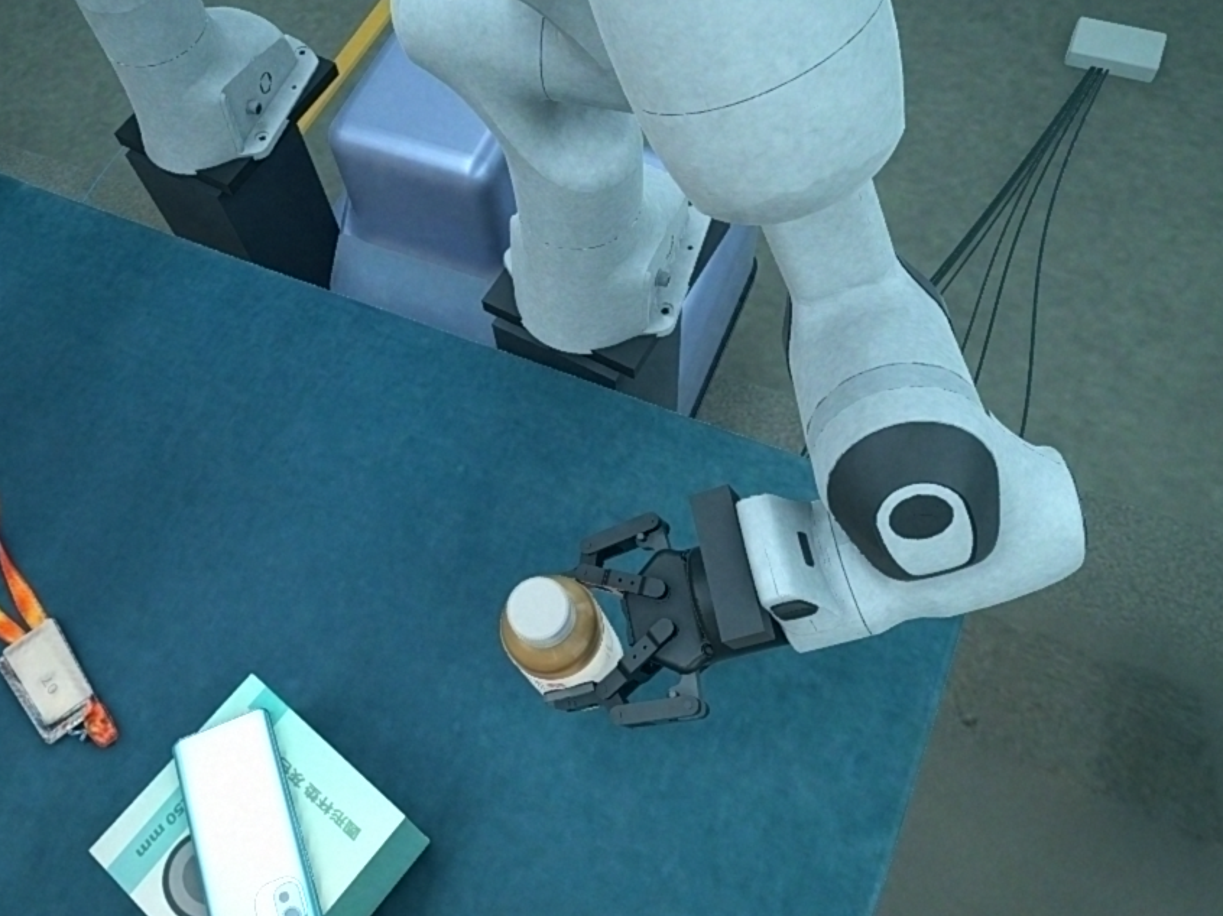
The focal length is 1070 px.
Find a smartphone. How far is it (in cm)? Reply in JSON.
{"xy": [245, 864], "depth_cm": 73.5}
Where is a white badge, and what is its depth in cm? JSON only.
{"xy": [51, 695], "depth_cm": 91.5}
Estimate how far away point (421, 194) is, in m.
1.18
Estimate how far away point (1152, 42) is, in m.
2.03
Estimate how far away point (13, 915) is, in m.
0.84
